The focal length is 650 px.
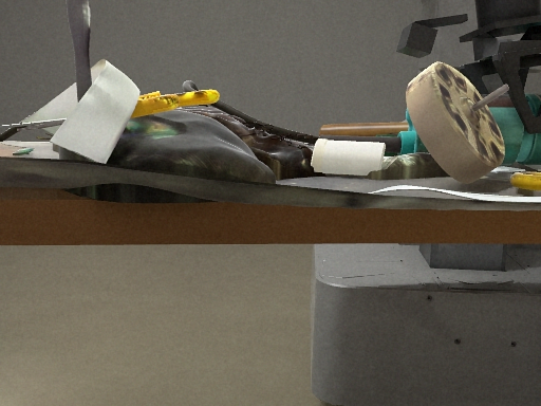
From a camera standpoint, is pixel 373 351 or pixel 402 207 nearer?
pixel 402 207

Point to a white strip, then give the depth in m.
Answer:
(487, 198), 0.430 m

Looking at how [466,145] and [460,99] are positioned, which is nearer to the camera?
[466,145]

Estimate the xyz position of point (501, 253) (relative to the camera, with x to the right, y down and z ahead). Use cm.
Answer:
(37.3, 8.1, 105.1)

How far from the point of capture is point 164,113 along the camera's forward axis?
494 millimetres

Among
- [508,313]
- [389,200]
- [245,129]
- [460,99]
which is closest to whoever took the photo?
[389,200]

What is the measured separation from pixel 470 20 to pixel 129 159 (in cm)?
73.1

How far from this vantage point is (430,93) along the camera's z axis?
49.3 cm

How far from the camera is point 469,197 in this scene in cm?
41.9

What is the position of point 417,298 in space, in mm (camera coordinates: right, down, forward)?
(214, 139, 943)

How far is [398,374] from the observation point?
966mm

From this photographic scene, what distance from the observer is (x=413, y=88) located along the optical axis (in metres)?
0.512

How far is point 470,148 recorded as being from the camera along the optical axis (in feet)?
1.584

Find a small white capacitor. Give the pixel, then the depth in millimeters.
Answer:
(369,158), 528 millimeters

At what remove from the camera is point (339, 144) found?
537 mm

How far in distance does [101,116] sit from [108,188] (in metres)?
0.045

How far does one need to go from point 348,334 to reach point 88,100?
0.649m

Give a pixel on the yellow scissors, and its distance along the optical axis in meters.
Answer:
(535, 181), 0.466 meters

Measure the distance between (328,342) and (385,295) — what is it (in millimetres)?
112

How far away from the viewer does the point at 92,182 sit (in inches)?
16.01
